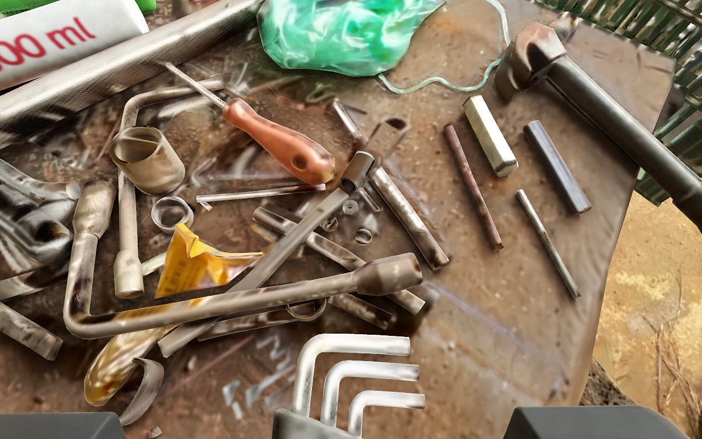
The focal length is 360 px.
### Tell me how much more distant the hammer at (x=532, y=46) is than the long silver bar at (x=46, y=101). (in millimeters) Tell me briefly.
Around 45 millimeters deeper.

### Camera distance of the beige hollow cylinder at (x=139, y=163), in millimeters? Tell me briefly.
253 millimeters or so.

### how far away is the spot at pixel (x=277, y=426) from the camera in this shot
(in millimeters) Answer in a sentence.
The camera is 134 millimeters from the spot at pixel (x=277, y=426).

